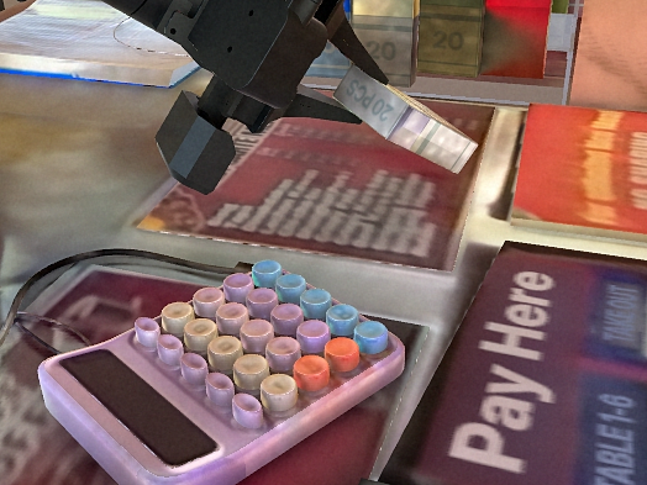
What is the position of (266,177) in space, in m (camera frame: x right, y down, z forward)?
(-0.041, -0.047, 0.608)

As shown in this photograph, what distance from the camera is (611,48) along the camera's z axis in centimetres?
68.0

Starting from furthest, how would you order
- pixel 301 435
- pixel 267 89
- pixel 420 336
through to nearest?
1. pixel 420 336
2. pixel 267 89
3. pixel 301 435

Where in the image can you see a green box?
[443, 48]

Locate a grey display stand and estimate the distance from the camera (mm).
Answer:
[488,90], 742 mm

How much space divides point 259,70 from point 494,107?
1.205 ft

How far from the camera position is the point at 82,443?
36.9 centimetres

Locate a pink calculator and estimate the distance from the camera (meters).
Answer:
[192,435], 0.354 meters

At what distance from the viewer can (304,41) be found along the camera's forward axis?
401 millimetres

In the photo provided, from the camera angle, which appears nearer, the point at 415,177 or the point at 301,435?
the point at 301,435

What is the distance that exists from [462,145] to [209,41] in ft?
0.63

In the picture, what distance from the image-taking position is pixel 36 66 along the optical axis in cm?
80.8

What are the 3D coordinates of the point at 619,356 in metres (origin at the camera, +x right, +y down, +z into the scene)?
(0.147, 0.056, 0.420)

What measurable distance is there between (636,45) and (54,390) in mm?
524

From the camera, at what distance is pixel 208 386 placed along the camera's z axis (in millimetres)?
373

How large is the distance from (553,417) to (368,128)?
0.35m

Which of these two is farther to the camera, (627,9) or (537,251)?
(627,9)

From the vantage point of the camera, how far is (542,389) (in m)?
0.40

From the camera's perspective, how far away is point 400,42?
0.73 m

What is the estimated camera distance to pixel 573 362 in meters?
0.42
